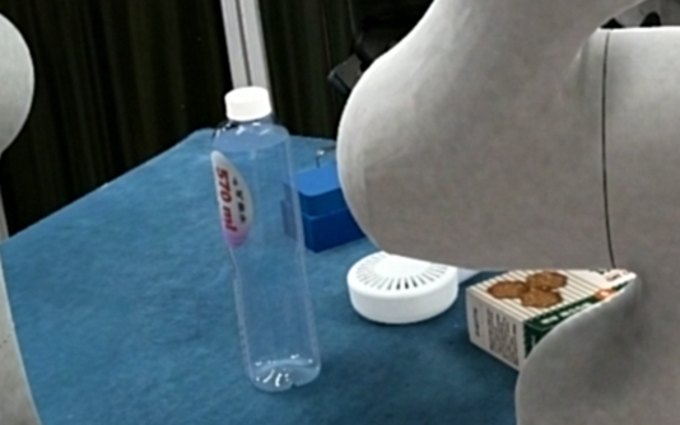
Q1. the clear water bottle at (271, 312) vs point (392, 132), which is further away
A1. the clear water bottle at (271, 312)

Q2. please estimate depth for point (545, 244)
A2. 724 mm

Q3. Give the depth of point (467, 136) relative to the camera.
A3. 698 mm

Q4. Is the gap between the camera and point (580, 360) smaller than 300 mm? Return a boolean.
A4. false

Q5. Guess how far point (425, 209) is from the lens.
A5. 727 mm

Q6. please estimate depth for point (546, 191)
A6. 705 mm

Q7. how far point (453, 150) from the clear water bottle at (271, 312)
A7. 560 mm

